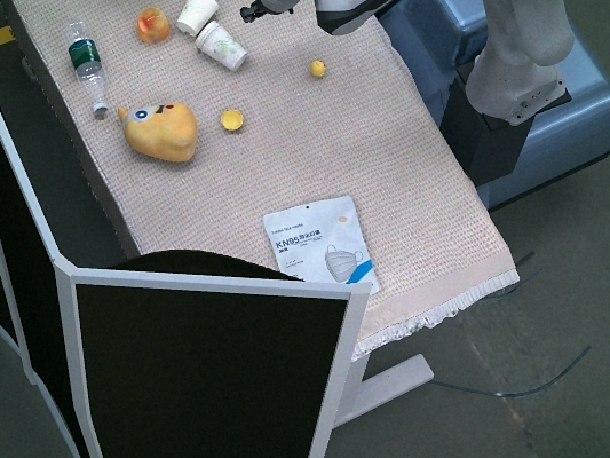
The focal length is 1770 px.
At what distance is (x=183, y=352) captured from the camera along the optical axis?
3.027m

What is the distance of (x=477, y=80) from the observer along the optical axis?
3.855 metres

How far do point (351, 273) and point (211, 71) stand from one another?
56.8cm

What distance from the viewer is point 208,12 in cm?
391.0

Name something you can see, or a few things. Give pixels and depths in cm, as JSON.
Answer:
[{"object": "white cups", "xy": [227, 46], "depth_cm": 386.0}, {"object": "clear plastic bottle", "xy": [76, 40], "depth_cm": 383.7}, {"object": "yellow plush toy", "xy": [141, 131], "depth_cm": 372.6}]

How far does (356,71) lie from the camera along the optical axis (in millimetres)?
3927

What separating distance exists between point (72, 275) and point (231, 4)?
1522 millimetres

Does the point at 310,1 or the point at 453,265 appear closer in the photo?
the point at 453,265

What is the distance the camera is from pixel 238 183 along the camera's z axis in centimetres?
379.2

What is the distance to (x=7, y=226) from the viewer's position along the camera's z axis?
10.939 ft

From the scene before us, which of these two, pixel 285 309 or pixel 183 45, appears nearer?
pixel 285 309

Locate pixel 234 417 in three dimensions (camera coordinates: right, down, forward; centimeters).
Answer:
(-13.2, 35.1, 329.3)

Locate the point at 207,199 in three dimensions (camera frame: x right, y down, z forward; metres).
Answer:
(-0.207, -0.062, 3.770)

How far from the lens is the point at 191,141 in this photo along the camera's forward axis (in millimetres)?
3740

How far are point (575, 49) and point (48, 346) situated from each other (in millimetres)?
1581

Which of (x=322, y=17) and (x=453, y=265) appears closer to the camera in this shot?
(x=322, y=17)

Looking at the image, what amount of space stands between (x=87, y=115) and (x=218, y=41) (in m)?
0.326

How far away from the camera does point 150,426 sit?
338.2cm
